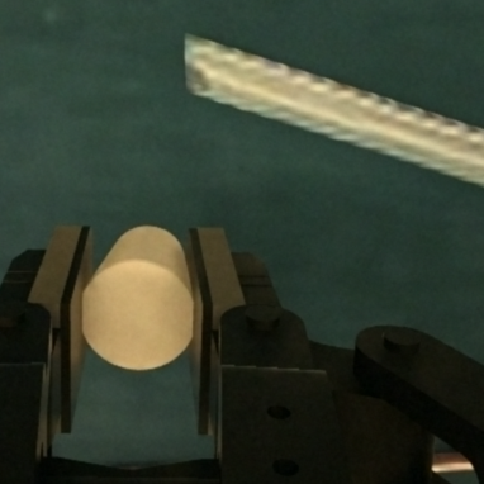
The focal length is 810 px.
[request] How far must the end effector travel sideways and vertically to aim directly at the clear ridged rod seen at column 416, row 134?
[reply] right: 7 cm; up: 2 cm
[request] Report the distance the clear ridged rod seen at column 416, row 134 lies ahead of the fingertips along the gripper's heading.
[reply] around 5 cm
